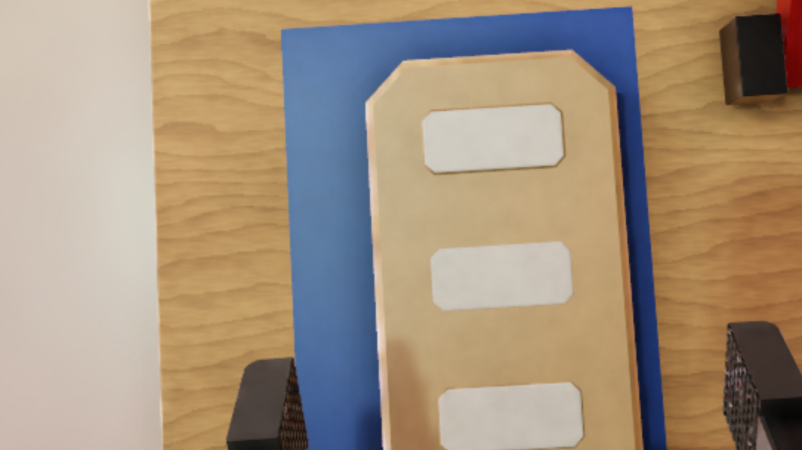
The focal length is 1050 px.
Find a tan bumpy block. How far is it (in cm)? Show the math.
Pixel: (497, 353)
Opposite edges: (375, 307), (631, 294)
Size in pixels = √((631 − 375)² + (307 − 294)²) = 256 px
Physical size ≈ 5.5 cm
Depth = focal length × physical size ÷ size in pixels = 1050 × 5.5 ÷ 256 = 22.6 cm
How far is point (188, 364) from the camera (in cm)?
24.3
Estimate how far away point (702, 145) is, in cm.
24.5
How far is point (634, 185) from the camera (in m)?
0.24
